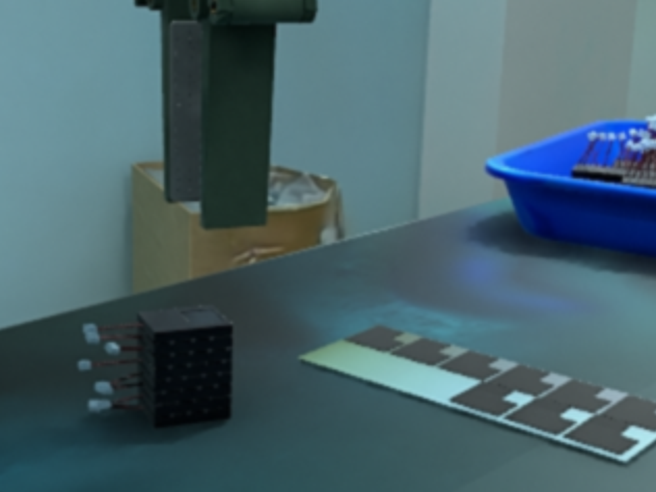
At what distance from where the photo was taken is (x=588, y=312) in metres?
0.591

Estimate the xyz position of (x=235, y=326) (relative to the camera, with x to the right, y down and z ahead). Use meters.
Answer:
(-0.044, 0.038, 0.548)

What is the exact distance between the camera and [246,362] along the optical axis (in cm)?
50.3

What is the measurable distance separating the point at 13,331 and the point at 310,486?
200mm

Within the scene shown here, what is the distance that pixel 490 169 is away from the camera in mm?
716

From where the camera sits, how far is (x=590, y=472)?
41.4 centimetres

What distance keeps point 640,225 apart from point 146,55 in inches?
63.46

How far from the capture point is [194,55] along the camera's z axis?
427mm

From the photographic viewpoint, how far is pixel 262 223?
0.409 meters

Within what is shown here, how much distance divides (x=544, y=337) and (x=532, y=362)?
1.41 inches

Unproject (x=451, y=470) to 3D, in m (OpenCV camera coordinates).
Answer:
(0.043, 0.078, 0.410)

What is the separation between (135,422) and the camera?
43.7 cm

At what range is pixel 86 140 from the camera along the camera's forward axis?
6.879 ft

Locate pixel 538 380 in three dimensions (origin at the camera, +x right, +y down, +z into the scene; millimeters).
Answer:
(87, 56, 490)

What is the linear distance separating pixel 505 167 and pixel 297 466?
0.353 m

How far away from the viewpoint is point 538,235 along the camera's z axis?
2.376 feet
